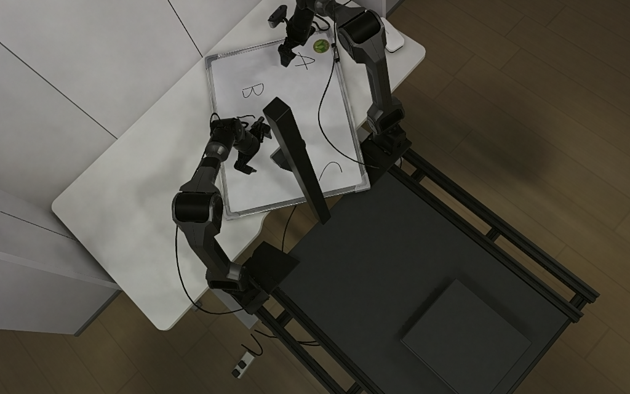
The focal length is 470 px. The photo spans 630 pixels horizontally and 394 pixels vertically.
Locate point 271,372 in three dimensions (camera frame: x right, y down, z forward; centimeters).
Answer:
(-18.7, 74.9, 201.3)

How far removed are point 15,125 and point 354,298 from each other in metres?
1.03

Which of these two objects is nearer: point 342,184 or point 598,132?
point 342,184

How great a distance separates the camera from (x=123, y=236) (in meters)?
1.46

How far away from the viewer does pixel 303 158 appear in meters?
0.98

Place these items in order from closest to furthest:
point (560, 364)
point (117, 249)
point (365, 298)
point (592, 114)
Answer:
point (365, 298) → point (117, 249) → point (560, 364) → point (592, 114)

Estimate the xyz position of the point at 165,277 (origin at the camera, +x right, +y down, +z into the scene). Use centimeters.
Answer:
(-44.5, 24.0, 140.2)

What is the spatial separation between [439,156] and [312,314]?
3.881ft

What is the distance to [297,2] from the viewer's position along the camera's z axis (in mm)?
1277

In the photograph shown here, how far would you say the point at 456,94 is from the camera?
7.575ft

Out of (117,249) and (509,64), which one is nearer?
(117,249)

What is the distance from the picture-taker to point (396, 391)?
124.6cm

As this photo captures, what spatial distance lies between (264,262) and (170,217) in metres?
0.34

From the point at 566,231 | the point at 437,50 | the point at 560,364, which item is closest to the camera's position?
the point at 560,364

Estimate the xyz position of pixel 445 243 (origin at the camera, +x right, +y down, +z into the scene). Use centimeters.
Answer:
(37.4, 13.3, 135.1)

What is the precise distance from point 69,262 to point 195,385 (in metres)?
0.99

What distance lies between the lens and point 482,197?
2.13m

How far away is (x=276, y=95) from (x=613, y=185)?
5.093 feet

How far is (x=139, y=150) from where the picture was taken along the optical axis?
155.5cm

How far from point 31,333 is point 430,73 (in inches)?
90.22

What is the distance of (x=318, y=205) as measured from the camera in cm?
125.5

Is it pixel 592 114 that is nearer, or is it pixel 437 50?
pixel 592 114

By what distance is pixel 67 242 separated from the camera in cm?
143.2
